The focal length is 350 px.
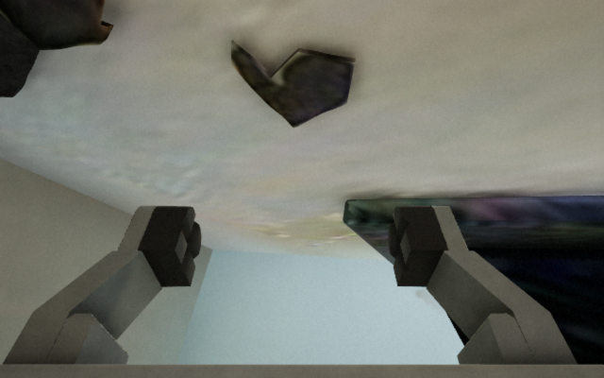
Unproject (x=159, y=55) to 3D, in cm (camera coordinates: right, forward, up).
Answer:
(-6.2, 15.1, 5.8)

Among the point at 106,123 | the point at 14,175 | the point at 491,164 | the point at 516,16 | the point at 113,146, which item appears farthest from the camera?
the point at 14,175

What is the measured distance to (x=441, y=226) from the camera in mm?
92

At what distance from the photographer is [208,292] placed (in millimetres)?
515

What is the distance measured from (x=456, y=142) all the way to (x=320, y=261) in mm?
297

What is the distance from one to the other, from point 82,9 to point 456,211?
200 mm

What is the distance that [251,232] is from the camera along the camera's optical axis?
15.81 inches

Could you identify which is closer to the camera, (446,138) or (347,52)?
(347,52)

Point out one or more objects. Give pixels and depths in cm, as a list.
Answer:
- dark angular scrap (304, 94): 14.9 cm

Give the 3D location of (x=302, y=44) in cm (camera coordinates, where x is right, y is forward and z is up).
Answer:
(0.0, 12.9, 5.3)

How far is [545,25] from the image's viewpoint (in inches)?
4.04

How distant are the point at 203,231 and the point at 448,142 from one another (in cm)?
35.5

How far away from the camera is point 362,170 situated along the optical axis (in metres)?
0.21

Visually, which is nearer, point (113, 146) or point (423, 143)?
point (423, 143)

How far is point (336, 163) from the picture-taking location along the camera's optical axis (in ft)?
0.68

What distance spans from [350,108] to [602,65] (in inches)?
3.43

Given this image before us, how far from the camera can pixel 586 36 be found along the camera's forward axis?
0.338ft

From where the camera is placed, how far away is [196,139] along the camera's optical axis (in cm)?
21.6
